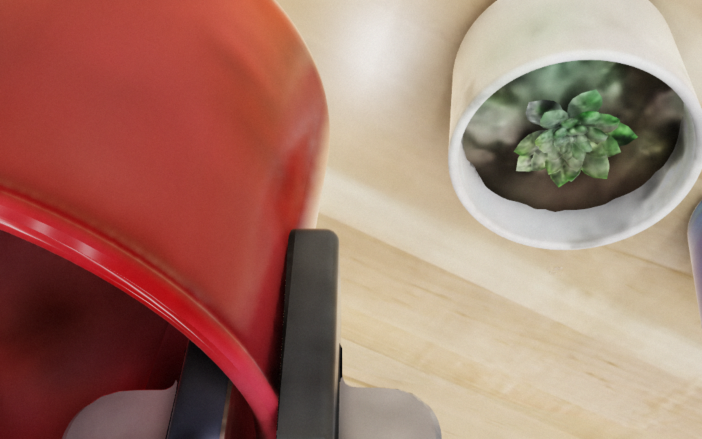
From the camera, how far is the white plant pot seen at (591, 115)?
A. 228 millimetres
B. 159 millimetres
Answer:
A
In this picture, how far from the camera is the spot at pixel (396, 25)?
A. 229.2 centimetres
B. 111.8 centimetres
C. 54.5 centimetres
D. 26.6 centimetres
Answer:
D
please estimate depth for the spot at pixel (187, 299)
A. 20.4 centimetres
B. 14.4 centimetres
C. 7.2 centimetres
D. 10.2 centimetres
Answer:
C
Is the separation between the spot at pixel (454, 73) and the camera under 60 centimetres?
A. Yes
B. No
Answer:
A
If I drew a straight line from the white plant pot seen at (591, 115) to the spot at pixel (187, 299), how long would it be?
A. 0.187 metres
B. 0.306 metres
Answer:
A
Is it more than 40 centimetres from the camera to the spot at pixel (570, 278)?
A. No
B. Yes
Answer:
A
